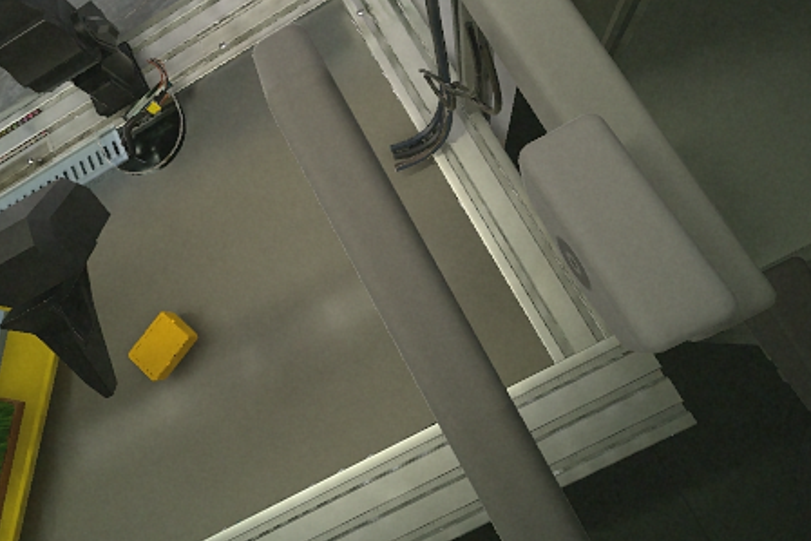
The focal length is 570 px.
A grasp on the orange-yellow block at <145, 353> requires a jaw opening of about 2.3 in.
